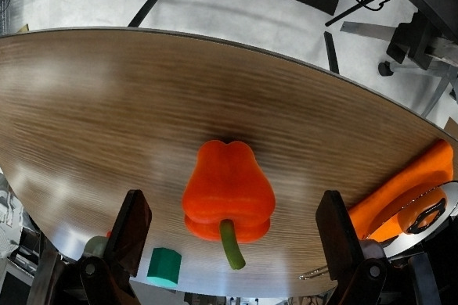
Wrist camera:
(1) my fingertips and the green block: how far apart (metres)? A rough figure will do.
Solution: I'd put it at 0.18m.
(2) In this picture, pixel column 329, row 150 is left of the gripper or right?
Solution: Pretty sure it's right.
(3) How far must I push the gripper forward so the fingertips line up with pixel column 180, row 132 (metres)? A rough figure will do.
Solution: About 0.03m along the axis.
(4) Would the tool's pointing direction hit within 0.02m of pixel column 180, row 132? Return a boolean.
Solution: False
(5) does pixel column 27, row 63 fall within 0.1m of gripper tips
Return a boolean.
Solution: False
